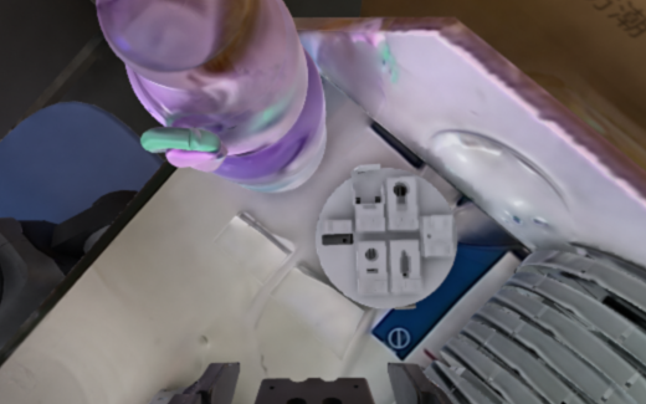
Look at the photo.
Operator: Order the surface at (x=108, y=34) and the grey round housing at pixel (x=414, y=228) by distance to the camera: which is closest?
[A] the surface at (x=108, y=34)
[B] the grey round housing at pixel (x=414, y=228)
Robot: [A] the surface at (x=108, y=34)
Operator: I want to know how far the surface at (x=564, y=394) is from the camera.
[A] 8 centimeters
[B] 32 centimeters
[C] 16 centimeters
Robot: [C] 16 centimeters
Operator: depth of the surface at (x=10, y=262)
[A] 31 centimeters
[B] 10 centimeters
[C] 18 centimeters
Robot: [A] 31 centimeters
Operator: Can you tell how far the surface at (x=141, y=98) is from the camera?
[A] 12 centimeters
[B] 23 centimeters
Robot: [A] 12 centimeters
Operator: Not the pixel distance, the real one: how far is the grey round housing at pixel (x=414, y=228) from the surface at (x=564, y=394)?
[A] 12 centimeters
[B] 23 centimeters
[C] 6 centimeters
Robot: [A] 12 centimeters
